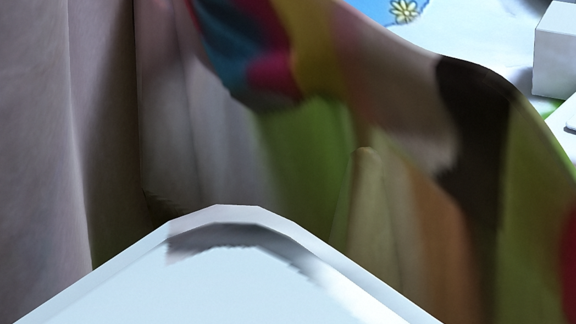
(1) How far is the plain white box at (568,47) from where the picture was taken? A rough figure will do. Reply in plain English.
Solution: Roughly 81 centimeters from the viewpoint.
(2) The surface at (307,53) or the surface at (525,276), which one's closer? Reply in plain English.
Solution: The surface at (525,276) is the nearer one.
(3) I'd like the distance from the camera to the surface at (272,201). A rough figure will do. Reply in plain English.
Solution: Close to 77 centimeters.
